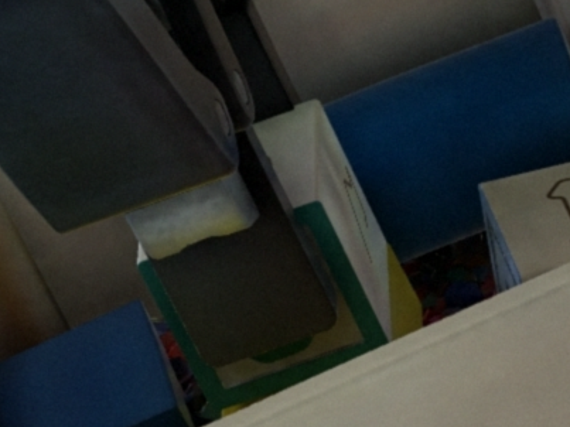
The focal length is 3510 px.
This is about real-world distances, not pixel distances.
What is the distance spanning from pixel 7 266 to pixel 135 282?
0.077 ft

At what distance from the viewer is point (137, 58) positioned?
0.451 metres

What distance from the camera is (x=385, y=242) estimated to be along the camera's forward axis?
554 millimetres

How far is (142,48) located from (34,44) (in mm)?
15

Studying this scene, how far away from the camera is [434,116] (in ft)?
1.865

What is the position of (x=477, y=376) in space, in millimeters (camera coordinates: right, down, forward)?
(26, 22, 471)

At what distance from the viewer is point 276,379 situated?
1.750 ft

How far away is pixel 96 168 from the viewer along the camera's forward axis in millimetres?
470

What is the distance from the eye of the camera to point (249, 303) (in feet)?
1.703

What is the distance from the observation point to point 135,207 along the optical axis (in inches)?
18.90

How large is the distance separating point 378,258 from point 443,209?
2.9 cm

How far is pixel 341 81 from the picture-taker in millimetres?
590

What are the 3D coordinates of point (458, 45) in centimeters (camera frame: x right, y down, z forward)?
(2.9, -2.8, 59.1)

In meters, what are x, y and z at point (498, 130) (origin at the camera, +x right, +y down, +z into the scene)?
(0.034, -0.013, 0.566)

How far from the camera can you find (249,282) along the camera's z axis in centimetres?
51.7

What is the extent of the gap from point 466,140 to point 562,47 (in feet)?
0.071
